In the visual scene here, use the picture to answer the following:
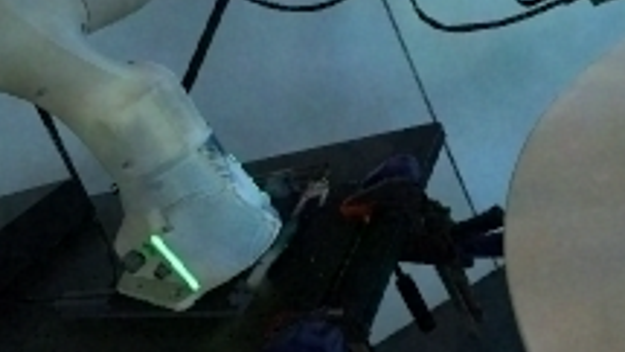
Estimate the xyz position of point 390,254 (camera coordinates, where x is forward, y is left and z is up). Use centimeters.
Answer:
(52.0, -9.0, -8.0)

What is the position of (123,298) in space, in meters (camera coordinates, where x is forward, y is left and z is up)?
(0.631, 0.216, -0.140)

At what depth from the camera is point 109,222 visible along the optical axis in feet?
3.359

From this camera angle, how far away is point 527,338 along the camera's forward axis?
1.095ft

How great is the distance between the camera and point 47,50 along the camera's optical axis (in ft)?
1.415

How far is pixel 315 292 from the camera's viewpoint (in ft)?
1.645

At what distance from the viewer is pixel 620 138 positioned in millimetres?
445

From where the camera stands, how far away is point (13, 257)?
3.270 feet

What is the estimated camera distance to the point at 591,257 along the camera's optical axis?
35.7cm

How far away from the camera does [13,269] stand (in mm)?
995

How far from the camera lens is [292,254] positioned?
1.895 feet

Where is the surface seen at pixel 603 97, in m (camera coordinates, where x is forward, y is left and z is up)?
(0.513, -0.336, 0.091)
